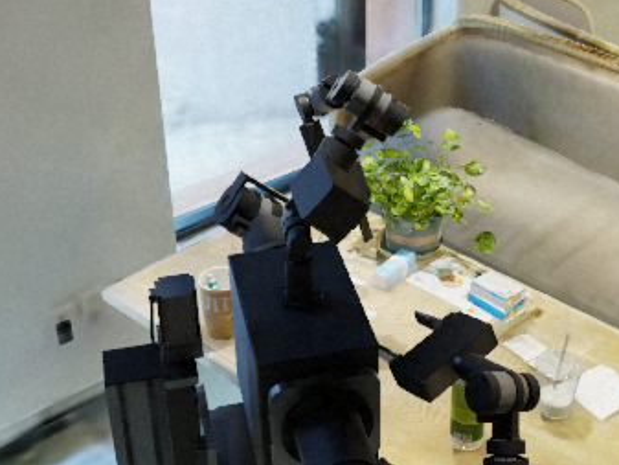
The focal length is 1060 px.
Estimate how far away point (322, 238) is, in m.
2.469
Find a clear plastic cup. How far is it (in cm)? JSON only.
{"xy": [553, 401], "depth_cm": 196.3}
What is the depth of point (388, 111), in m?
1.975
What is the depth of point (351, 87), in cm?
195.6
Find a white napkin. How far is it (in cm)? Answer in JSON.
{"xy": [614, 386], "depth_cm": 207.3}
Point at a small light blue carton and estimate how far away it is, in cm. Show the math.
Location: (381, 278)
Edge pixels: (373, 286), (415, 253)
Size in pixels = √((415 − 373)² + (286 − 253)²) = 53 px
Real size ≈ 12.4 cm
Depth = focal length × real size / size in pixels = 1060 × 12.4 / 53 = 248.0 cm
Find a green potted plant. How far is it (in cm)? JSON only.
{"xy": [421, 236], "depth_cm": 241.9}
